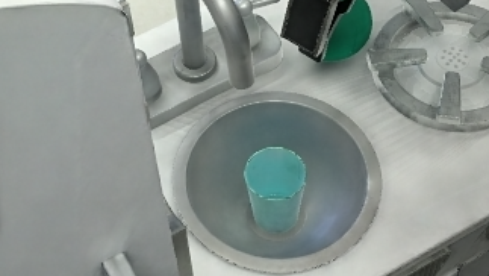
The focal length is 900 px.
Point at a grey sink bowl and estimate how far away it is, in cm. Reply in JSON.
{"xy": [333, 153], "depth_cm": 75.7}
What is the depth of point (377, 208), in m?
0.69
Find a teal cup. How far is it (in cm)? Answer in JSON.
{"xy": [280, 190], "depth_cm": 76.7}
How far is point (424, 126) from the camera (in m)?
0.73
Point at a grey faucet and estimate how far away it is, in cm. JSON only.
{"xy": [226, 15], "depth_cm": 62.6}
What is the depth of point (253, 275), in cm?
66.9
